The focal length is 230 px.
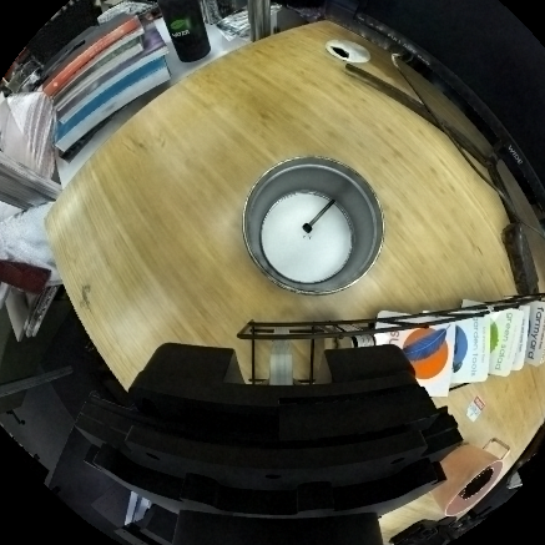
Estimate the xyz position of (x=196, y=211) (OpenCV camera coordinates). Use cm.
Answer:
(-9.2, -7.2, 25.9)

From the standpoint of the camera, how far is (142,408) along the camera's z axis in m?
0.039

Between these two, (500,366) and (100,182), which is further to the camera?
(100,182)

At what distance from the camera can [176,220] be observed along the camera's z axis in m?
0.259

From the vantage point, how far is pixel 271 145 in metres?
0.261

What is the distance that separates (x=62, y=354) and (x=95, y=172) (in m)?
1.522

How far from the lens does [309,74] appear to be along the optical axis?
269mm

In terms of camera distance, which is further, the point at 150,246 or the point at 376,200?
the point at 150,246

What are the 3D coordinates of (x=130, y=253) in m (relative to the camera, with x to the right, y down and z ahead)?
(-0.185, -0.021, 0.258)

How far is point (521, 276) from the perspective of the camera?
217mm

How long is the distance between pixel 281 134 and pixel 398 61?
34.5 centimetres

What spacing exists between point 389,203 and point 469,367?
23.0 cm

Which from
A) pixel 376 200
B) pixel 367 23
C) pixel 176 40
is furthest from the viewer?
pixel 176 40

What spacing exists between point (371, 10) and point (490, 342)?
0.544 m

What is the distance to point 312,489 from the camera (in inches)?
1.00

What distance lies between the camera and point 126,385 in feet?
0.812

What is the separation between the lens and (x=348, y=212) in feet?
0.724
